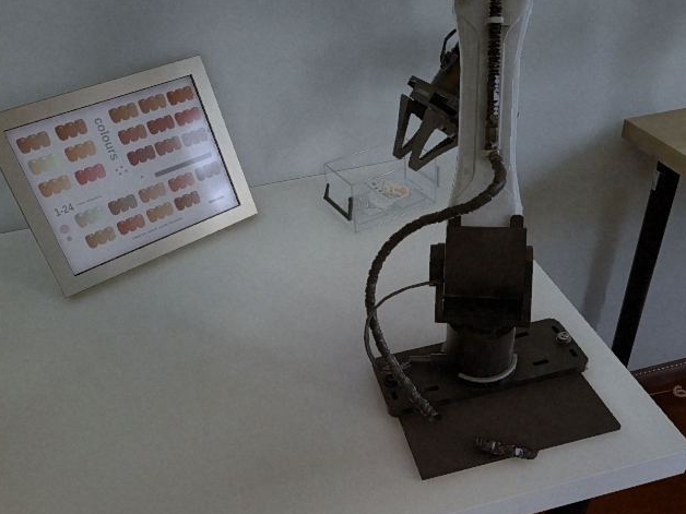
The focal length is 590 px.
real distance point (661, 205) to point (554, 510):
657 millimetres
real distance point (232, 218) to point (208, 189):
52 millimetres
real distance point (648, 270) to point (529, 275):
752 millimetres
